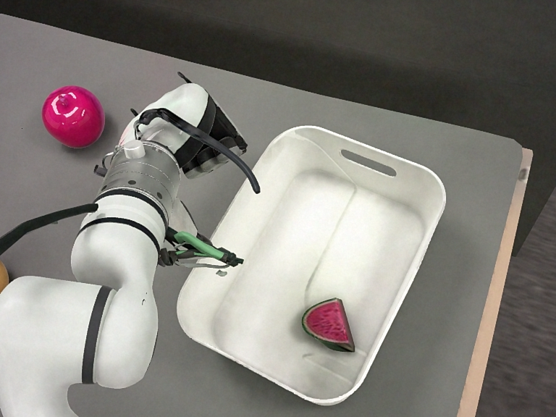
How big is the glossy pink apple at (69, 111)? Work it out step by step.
True size ~ 8.5 cm
Edges: (51, 93), (97, 139)
Apparent size = sqrt((97 - 51)**2 + (139 - 93)**2) = 65 px
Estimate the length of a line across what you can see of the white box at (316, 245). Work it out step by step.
True size ~ 28.9 cm
Edges: (254, 371), (367, 144)
Apparent size = sqrt((367 - 254)**2 + (371 - 144)**2) = 254 px
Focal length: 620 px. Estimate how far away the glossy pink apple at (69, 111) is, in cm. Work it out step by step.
Distance = focal length * true size / apparent size = 620 * 8.5 / 65 = 81.1 cm
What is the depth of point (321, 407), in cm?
67.9
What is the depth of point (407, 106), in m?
1.148
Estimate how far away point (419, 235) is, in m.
0.748
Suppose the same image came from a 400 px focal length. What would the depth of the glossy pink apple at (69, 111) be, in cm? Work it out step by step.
Distance = focal length * true size / apparent size = 400 * 8.5 / 65 = 52.3 cm
